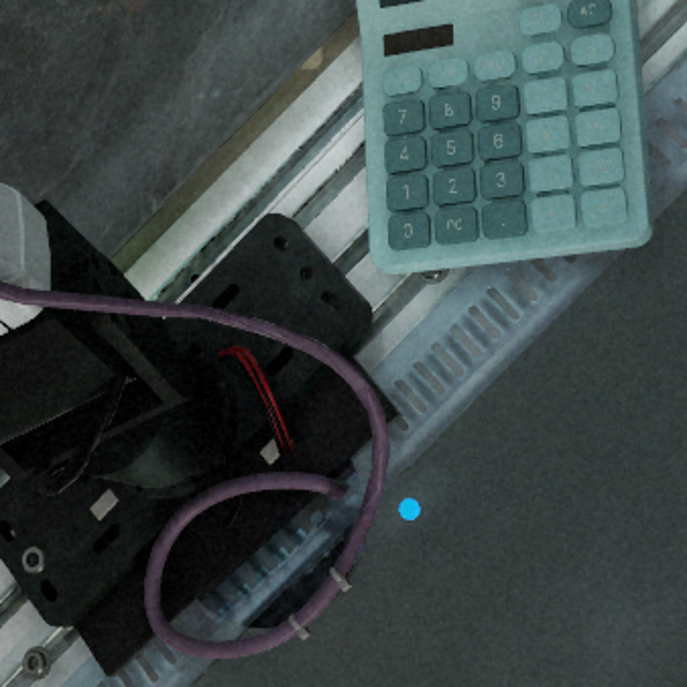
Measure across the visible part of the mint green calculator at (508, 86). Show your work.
Physical span ~ 12.0 cm
Edge pixels: (364, 97), (641, 76)
Apparent span = sqrt((641 - 364)**2 + (97 - 76)**2) = 278 px
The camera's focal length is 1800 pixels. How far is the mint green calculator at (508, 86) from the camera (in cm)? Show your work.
Distance from the camera = focal length * physical span / apparent span = 1800 * 12.0 / 278 = 77.7 cm
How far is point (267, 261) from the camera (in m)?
0.786
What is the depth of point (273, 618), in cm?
77.6
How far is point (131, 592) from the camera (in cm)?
78.2
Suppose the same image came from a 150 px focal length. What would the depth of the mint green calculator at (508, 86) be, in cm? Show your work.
Distance from the camera = focal length * physical span / apparent span = 150 * 12.0 / 278 = 6.5 cm
